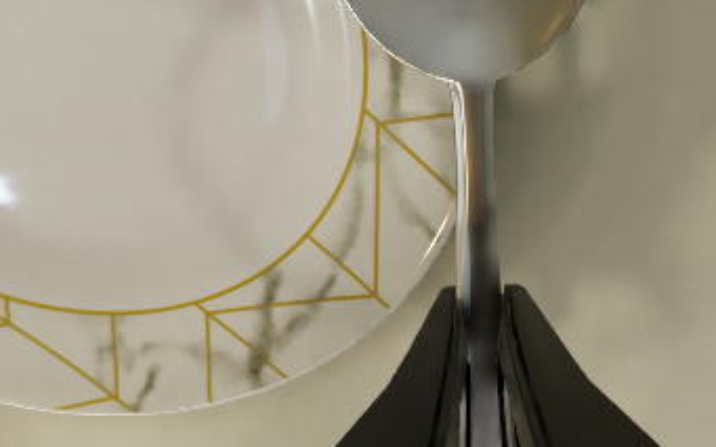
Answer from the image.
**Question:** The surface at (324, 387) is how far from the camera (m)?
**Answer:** 0.215 m.

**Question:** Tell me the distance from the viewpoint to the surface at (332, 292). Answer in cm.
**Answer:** 17.2 cm.

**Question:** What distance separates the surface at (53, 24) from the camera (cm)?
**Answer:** 16.7 cm.

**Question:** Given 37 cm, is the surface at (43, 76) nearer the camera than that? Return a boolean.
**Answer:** True

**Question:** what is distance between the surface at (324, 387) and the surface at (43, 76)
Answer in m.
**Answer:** 0.145 m.

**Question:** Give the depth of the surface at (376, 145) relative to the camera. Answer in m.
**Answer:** 0.148 m.

